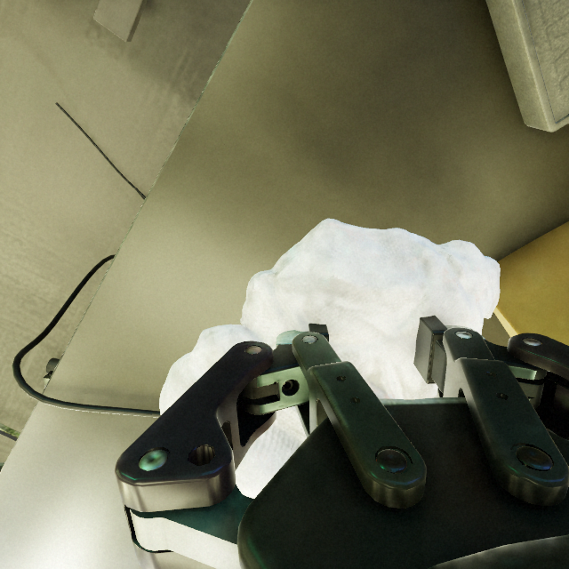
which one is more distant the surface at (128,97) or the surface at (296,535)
surface at (128,97)
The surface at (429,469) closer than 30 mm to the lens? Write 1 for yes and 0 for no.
0
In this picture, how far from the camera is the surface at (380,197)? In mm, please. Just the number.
296
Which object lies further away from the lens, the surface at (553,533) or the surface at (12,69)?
surface at (12,69)
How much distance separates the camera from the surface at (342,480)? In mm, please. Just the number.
72
